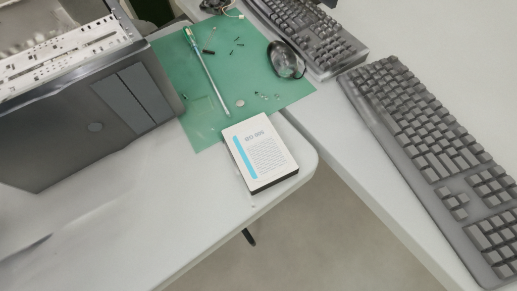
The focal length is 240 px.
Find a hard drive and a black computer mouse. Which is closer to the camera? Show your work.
Hard drive: at (251, 153), depth ≈ 45.1 cm
Black computer mouse: at (283, 66), depth ≈ 55.4 cm
Comparison: 45.1 < 55.4
Closer to the camera: hard drive
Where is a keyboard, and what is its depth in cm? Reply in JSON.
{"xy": [464, 208], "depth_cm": 38.6}
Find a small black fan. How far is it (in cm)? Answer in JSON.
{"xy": [208, 8], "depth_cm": 70.8}
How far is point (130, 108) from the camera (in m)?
0.446
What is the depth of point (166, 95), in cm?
47.7
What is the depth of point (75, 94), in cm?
37.3
